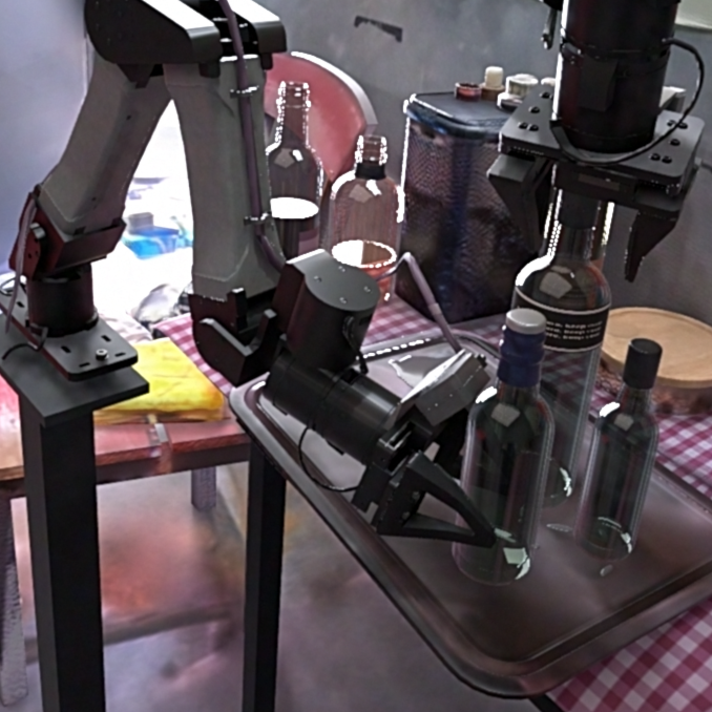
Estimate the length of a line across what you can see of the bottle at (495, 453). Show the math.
True span ≈ 5.9 cm
Edges: (464, 448), (549, 462)
Span in pixels = √((549 − 464)² + (462 − 448)²) = 86 px
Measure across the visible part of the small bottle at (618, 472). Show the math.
True span ≈ 4.8 cm
Edges: (586, 464), (649, 480)
Span in pixels = √((649 − 586)² + (480 − 464)²) = 65 px
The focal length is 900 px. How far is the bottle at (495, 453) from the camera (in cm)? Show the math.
Distance from the camera = focal length × true span / span in pixels = 900 × 5.9 / 86 = 61.7 cm
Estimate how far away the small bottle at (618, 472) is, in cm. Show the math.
Distance from the camera = focal length × true span / span in pixels = 900 × 4.8 / 65 = 66.5 cm
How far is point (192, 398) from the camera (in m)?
1.294
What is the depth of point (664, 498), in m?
0.782
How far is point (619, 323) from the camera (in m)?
1.002
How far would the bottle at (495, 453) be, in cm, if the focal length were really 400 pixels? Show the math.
Distance from the camera = focal length × true span / span in pixels = 400 × 5.9 / 86 = 27.4 cm
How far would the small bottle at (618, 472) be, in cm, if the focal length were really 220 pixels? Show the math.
Distance from the camera = focal length × true span / span in pixels = 220 × 4.8 / 65 = 16.2 cm
